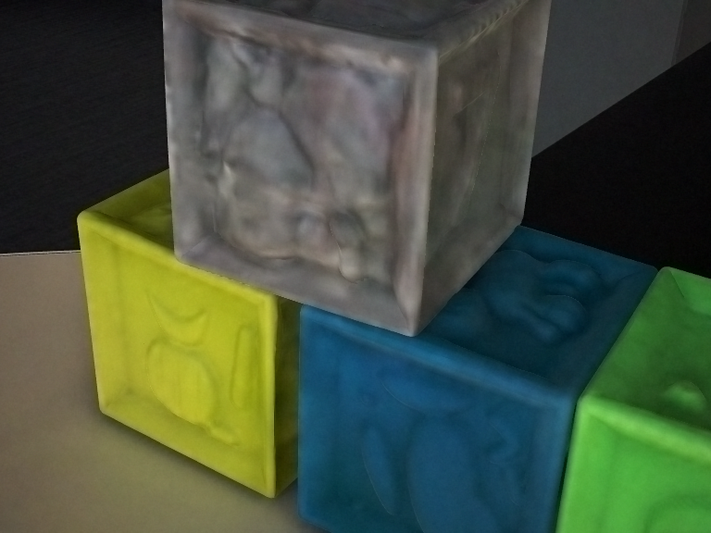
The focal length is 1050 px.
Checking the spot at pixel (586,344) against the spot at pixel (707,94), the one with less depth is the spot at pixel (586,344).
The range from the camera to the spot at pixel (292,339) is 22 cm.
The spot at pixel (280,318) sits 21 cm from the camera.
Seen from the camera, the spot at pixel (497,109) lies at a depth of 21 cm.
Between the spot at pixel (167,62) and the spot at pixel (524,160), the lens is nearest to the spot at pixel (167,62).
